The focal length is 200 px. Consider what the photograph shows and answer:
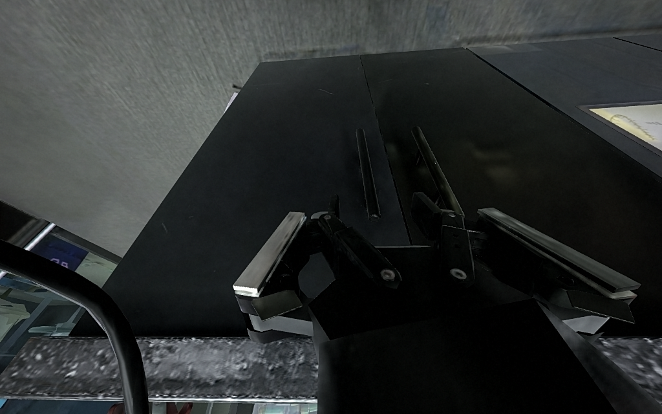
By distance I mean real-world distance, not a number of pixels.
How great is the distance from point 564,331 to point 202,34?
0.967 m

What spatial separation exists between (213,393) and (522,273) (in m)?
0.198

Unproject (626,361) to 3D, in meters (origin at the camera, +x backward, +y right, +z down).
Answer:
(-0.131, 0.193, 0.100)

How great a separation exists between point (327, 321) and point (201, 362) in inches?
5.56

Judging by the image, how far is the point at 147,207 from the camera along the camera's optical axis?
4.461 ft

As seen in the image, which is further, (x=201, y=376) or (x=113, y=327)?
(x=201, y=376)

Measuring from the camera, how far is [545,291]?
0.248 feet

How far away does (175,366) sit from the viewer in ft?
0.470

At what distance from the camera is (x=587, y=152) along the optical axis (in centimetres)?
27.5

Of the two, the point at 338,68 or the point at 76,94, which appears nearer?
the point at 338,68

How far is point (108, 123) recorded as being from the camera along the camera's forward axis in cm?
89.4

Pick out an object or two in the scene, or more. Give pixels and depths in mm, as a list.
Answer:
- cabinet door [653, 42]: 530 mm

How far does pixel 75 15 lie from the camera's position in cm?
62.2

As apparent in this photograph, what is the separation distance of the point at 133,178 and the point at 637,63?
196.3cm

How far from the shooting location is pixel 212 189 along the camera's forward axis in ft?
0.911

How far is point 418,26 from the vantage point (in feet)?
2.089

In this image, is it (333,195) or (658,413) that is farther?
(333,195)

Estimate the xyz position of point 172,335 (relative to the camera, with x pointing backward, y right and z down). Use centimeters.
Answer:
(-16.8, -13.3, 10.8)
